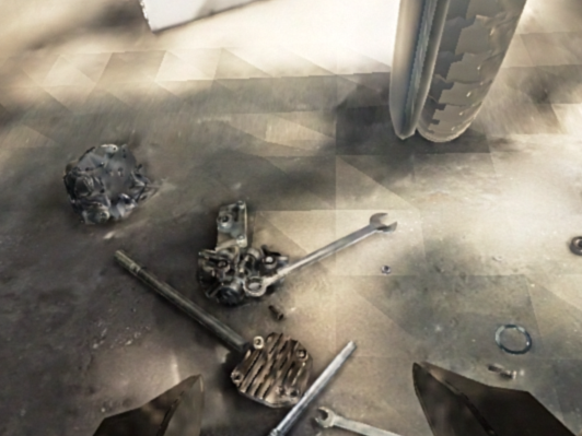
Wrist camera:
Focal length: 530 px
What is the forward (approach-axis) distance from the jaw tips to the motorcycle at pixel column 447, row 51 in cm? Reply in plain English. -> Depth-wise, along the approach, the motorcycle at pixel column 447, row 51 lies in front of the fingers by 39.3 cm.
Is the motorcycle at pixel column 447, row 51 positioned to the left or right of the gripper in this frame? Reply in plain English. -> To grasp the motorcycle at pixel column 447, row 51, the jaws have to slide right.
Tool frame: the motorcycle at pixel column 447, row 51's up/down offset from the tool axis in cm? Reply in plain English. -> Seen from the wrist camera, the motorcycle at pixel column 447, row 51 sits off the gripper axis vertically, at 15.1 cm up.
